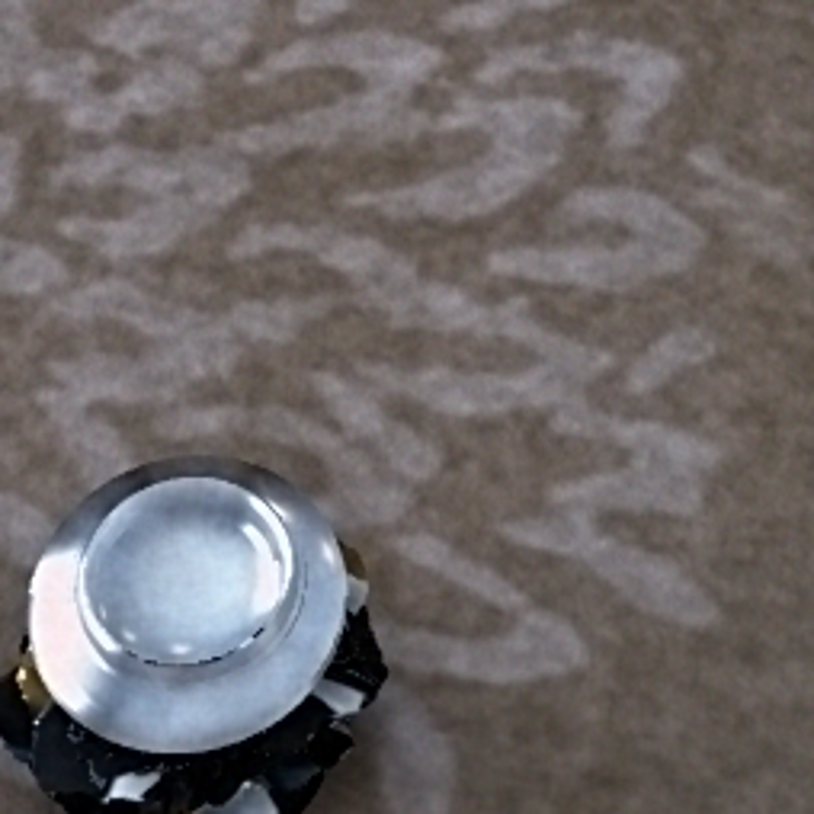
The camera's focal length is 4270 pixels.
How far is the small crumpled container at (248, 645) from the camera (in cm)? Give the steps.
True size ≈ 7.6 cm
Edge pixels: (49, 797), (326, 521)
Size in the image = sqrt((326 - 49)^2 + (797 - 521)^2) = 391 px
Depth = focal length * true size / size in the image = 4270 * 7.6 / 391 = 83.0 cm
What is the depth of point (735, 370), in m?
0.933
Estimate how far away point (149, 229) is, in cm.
96.5
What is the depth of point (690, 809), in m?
0.850
